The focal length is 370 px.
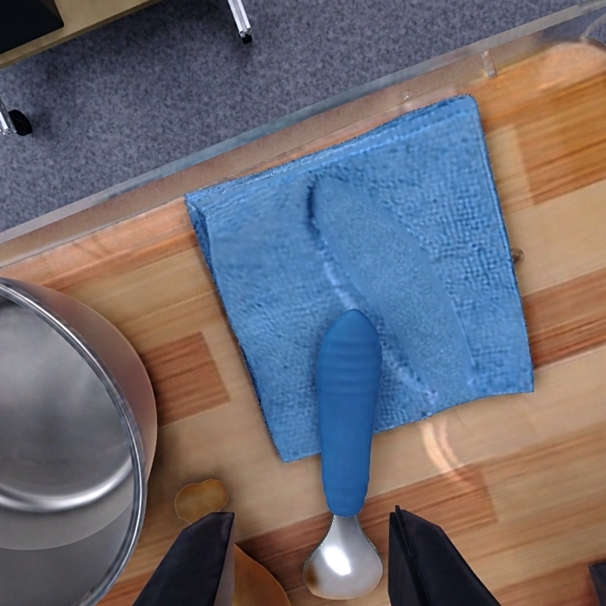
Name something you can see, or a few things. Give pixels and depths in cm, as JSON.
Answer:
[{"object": "blue folded cloth", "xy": [260, 237], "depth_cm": 12.5}, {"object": "spoon", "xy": [352, 385], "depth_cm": 12.4}]

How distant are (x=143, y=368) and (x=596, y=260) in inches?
6.82

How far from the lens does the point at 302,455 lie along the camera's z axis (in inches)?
5.64

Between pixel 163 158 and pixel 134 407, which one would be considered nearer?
pixel 134 407

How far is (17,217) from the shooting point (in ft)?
2.369

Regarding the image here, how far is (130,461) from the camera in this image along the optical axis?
0.496 ft

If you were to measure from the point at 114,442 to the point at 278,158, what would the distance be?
0.129m

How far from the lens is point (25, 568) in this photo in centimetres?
13.4

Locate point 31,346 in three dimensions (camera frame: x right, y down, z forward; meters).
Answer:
(-0.105, 0.017, 0.144)

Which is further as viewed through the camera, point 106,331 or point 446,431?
point 446,431

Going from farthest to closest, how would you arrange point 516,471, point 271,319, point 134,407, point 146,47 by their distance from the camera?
point 146,47 → point 516,471 → point 271,319 → point 134,407

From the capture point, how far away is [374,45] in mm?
675

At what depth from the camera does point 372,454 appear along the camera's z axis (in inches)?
6.01

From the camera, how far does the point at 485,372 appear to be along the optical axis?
0.138 m

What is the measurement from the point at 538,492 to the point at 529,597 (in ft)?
0.168

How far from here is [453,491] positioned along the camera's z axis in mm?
155

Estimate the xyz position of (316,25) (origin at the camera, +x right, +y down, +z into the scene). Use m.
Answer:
(0.024, -0.501, 0.669)

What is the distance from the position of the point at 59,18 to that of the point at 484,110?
72.8 cm
